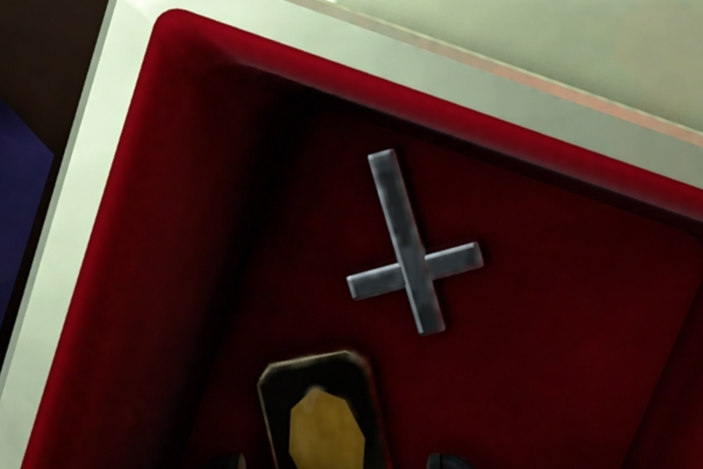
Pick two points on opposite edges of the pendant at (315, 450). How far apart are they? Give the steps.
Real size ≈ 1.2 cm
Edge pixels: (272, 460), (386, 436)
Apparent size = √((386 - 272)² + (460 - 436)²) = 116 px
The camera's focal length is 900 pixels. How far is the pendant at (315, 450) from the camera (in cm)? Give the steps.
Depth = focal length · real size / apparent size = 900 · 1.2 / 116 = 9.3 cm
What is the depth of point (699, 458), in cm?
8.8
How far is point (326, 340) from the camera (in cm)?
9.5
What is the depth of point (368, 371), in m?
0.092
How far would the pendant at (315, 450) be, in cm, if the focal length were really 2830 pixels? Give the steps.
Depth = focal length · real size / apparent size = 2830 · 1.2 / 116 = 29.3 cm
